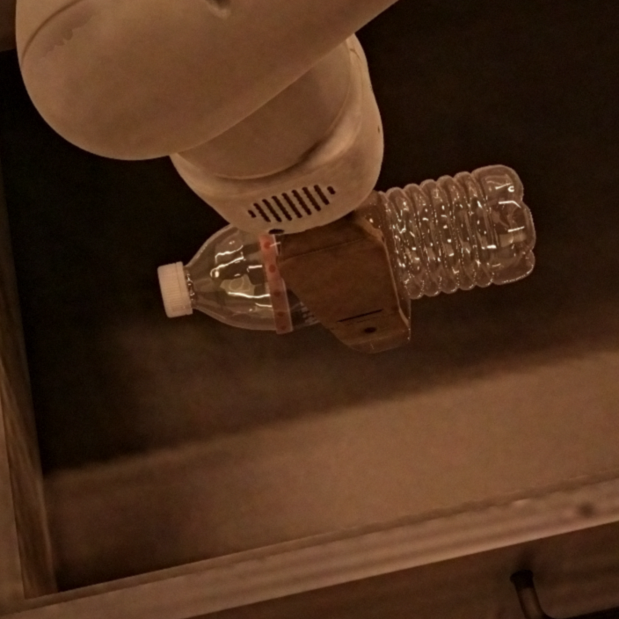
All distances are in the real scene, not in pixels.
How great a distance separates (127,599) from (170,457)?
0.576 feet

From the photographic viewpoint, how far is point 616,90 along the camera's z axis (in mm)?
953

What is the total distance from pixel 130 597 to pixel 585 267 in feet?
1.128

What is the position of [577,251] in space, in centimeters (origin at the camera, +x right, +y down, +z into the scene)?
(14.9, -3.2, 89.0)

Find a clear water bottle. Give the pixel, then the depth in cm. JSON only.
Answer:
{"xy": [451, 232], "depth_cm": 83.3}

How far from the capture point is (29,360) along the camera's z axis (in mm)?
878

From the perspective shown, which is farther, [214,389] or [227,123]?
[214,389]

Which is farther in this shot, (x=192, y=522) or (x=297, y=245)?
(x=192, y=522)

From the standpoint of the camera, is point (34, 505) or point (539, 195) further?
point (539, 195)

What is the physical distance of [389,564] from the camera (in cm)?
66.6

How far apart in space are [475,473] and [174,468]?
6.11 inches

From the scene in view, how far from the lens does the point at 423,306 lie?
2.878 ft

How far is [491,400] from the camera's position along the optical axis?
0.840 m

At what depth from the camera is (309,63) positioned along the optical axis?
0.472 m

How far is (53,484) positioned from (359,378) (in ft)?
0.556

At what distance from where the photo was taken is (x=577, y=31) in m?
0.982

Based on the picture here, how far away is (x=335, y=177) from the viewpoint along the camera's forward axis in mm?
610

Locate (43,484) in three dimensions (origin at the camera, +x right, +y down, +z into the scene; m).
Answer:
(-0.138, 0.090, 0.833)
